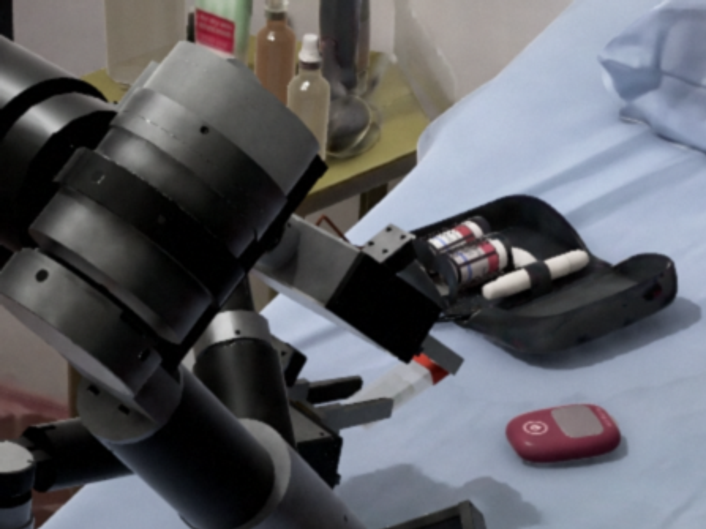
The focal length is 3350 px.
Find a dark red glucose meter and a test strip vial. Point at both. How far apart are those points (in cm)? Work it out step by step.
Dark red glucose meter: pixel (539, 430), depth ≈ 237.6 cm
Test strip vial: pixel (487, 259), depth ≈ 256.0 cm
Offset in the image plane ≈ 13.9 cm
Depth offset = 256.0 − 237.6 = 18.4 cm
Distance = √(offset in the image plane² + depth offset²) = √(13.9² + 18.4²) = 23.1 cm
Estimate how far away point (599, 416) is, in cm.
239.7
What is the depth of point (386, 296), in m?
2.136
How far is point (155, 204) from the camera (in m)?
1.525
